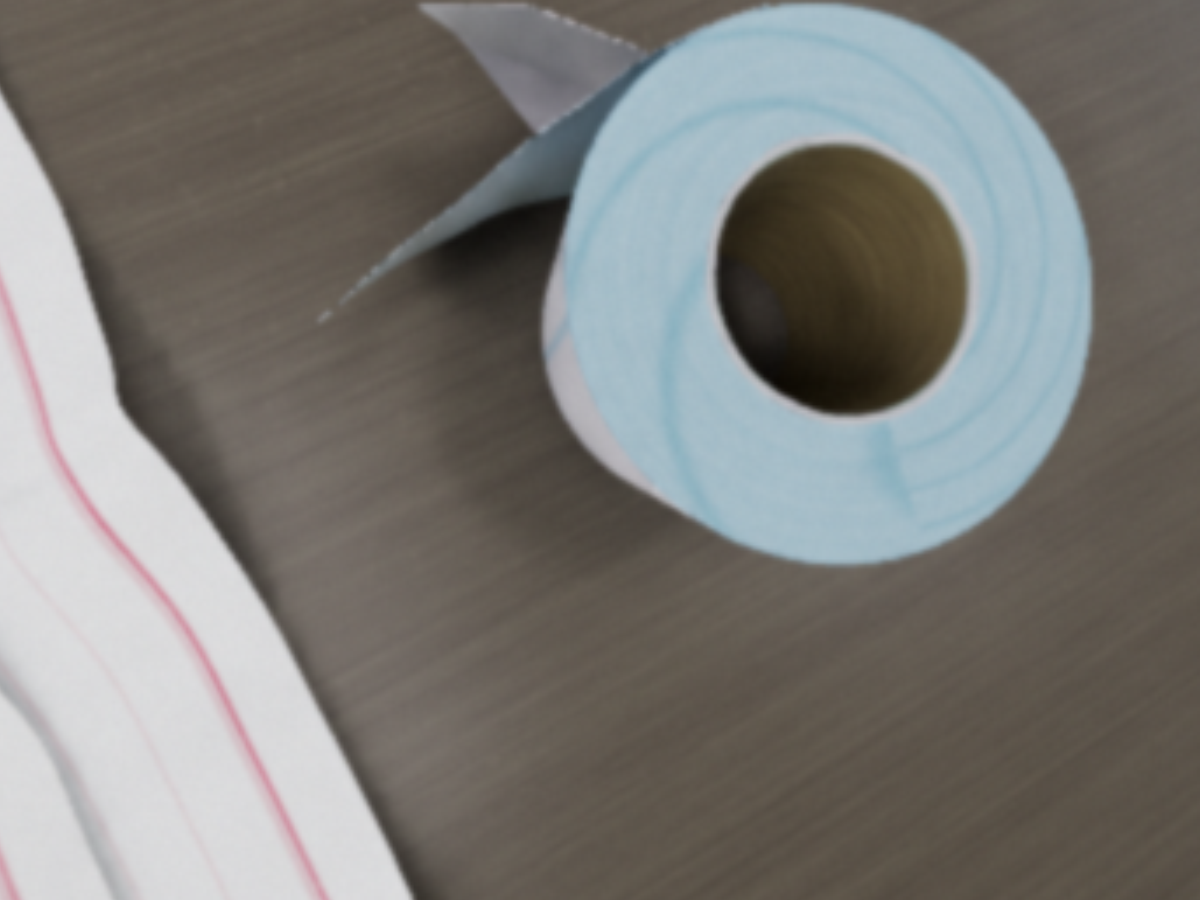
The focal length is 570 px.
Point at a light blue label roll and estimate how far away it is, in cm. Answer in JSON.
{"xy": [872, 110], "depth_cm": 8.9}
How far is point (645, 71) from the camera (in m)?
0.084
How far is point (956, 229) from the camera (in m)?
0.090
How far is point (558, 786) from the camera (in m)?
0.137
